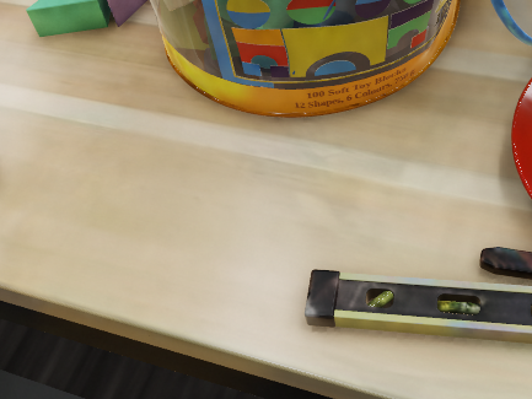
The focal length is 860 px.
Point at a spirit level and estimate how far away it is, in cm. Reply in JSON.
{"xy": [415, 300], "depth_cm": 62.7}
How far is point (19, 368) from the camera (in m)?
1.875
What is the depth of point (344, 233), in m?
0.689
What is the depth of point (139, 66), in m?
0.833
